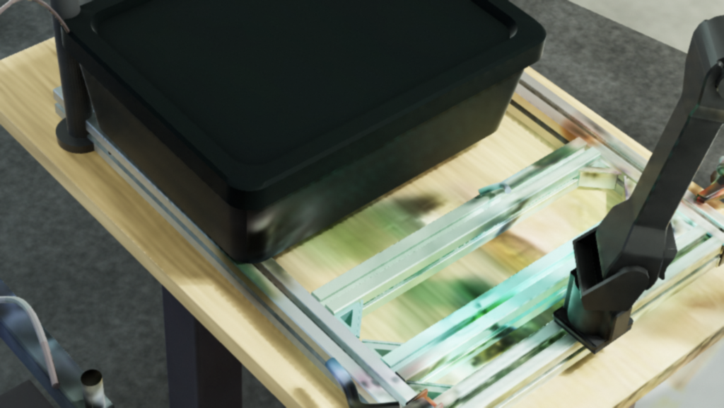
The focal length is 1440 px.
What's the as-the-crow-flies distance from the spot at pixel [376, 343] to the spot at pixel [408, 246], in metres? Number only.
0.15
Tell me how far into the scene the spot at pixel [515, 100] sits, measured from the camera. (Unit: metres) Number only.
1.88
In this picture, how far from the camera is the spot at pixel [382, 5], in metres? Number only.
1.76
